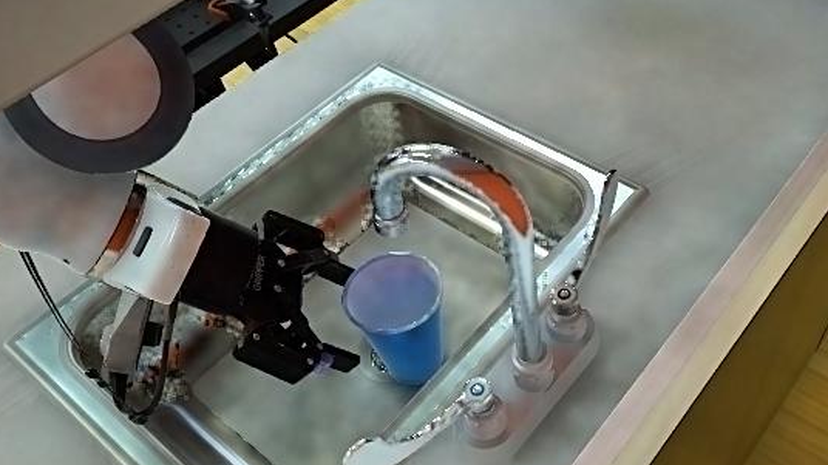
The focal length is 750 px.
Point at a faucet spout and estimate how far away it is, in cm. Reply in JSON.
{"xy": [393, 221], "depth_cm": 46.5}
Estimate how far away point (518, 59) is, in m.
0.850
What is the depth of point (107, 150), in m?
0.426
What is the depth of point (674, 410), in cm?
52.7
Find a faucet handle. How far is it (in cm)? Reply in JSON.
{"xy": [558, 300], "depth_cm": 56.3}
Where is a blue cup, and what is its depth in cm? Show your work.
Pixel: (403, 339)
Edges: (349, 318), (441, 318)
Apparent size = 441 − 349 = 92 px
Physical size ≈ 8.2 cm
Distance from the camera = focal length × physical size / apparent size = 750 × 8.2 / 92 = 66.8 cm
